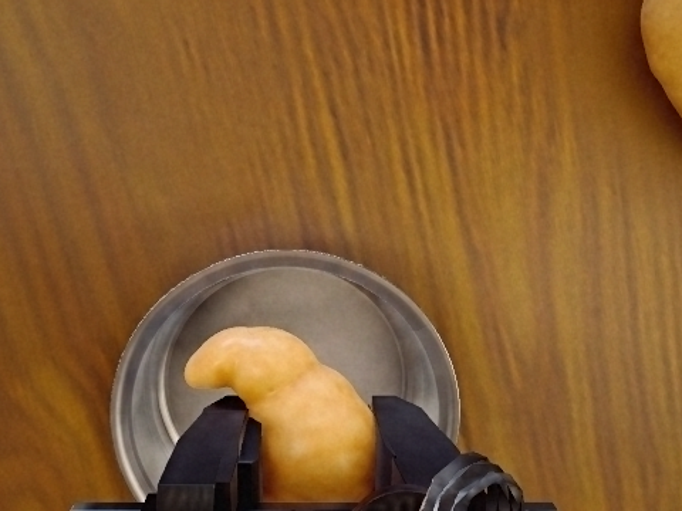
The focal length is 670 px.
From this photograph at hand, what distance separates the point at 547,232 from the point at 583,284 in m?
0.021

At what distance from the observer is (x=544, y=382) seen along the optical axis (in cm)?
22.6

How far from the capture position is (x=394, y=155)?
20.9 centimetres

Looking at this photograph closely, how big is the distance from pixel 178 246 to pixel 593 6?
5.75 inches

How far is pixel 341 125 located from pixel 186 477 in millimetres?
118

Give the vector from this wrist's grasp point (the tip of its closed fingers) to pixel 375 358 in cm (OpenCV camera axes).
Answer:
(1.9, -1.6, 4.3)

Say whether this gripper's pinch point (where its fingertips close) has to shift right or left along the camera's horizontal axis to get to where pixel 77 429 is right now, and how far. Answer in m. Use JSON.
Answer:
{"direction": "left", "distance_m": 0.080}

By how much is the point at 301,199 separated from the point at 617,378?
12.1cm

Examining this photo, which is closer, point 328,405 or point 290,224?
point 328,405

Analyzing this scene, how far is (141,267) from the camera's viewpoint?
0.208 metres

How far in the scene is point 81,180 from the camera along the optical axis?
202mm

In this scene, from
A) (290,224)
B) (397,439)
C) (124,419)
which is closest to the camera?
(397,439)

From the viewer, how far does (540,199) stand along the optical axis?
215 mm

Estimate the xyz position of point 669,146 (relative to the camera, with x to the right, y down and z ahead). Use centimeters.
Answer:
(10.3, -3.4, 21.6)

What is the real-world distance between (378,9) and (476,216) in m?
0.070

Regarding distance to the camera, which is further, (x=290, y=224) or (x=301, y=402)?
(x=290, y=224)

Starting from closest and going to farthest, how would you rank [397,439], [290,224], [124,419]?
[397,439] → [124,419] → [290,224]

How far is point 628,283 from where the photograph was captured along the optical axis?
8.76 inches

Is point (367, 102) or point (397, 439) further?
point (367, 102)

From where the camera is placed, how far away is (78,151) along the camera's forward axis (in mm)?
200

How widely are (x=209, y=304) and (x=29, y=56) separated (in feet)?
0.304

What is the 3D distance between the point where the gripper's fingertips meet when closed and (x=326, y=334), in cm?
4.7

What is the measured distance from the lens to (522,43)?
20.6cm

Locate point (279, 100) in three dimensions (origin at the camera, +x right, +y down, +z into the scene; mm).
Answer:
(-19, -47, 203)

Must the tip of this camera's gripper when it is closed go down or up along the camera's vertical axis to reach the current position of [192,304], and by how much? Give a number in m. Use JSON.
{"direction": "up", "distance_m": 0.034}

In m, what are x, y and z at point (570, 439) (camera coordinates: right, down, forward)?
(0.077, 0.062, 0.231)

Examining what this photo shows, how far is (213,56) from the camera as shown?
0.199 m
